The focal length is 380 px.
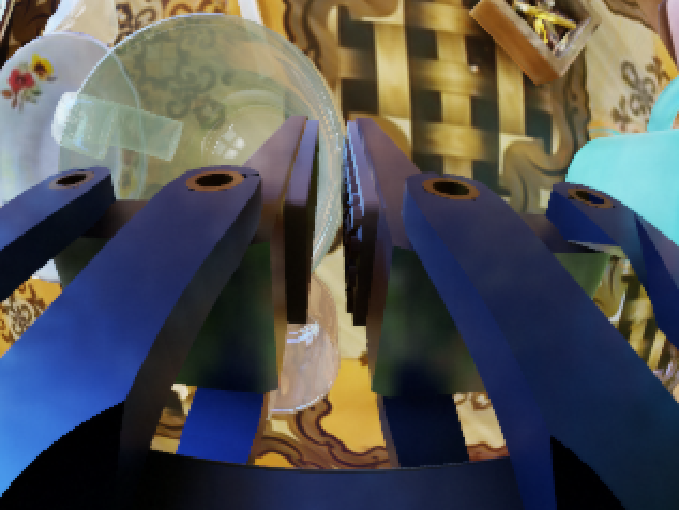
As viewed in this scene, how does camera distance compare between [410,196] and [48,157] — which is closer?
[410,196]

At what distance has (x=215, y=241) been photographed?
26 millimetres

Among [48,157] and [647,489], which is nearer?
[647,489]

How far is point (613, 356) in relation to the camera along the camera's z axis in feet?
0.056

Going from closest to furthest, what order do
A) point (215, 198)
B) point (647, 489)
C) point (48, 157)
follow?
point (647, 489), point (215, 198), point (48, 157)

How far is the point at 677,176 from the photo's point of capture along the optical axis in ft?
0.471

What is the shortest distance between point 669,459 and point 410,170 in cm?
5.1

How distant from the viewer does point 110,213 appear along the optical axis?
39mm

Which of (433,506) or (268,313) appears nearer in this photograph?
(433,506)

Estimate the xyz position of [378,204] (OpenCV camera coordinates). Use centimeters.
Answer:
(0.5, -0.6, 4.7)

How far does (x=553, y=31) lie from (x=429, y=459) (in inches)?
12.17

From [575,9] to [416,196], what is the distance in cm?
30.4

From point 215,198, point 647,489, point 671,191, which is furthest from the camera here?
point 671,191

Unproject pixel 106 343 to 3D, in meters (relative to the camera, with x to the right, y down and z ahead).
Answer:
(-0.012, 0.005, 0.017)

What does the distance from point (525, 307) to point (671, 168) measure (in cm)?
21.9

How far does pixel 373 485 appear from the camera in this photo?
0.016 meters

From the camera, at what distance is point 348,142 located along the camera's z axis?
0.079 metres

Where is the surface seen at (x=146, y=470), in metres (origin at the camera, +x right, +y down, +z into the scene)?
(-0.009, 0.011, 0.015)

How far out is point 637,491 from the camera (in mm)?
10

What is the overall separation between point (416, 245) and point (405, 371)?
1.8 cm

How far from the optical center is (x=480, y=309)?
22mm

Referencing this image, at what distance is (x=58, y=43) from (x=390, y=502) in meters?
0.316

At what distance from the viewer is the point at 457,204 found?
1.34 inches
